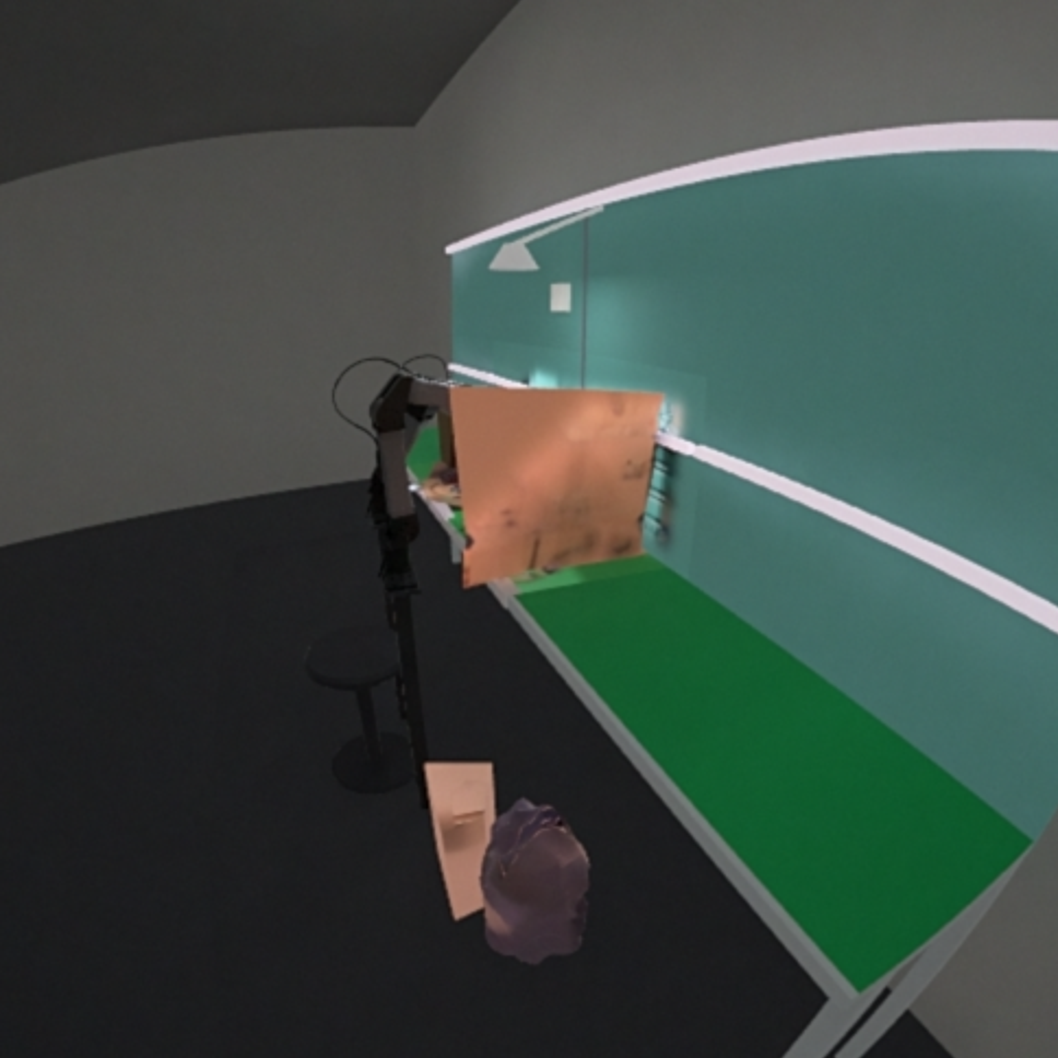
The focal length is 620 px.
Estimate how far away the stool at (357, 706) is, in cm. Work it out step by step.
Physical size ≈ 51.5 cm
Opposite edges: (346, 627), (369, 793)
Size in pixels = sqrt((369 - 346)^2 + (793 - 627)^2) = 168 px
Depth = focal length * physical size / size in pixels = 620 * 51.5 / 168 = 190.1 cm
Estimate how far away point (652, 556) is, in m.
1.54
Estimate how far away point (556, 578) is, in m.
1.41
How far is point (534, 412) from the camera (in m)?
1.20
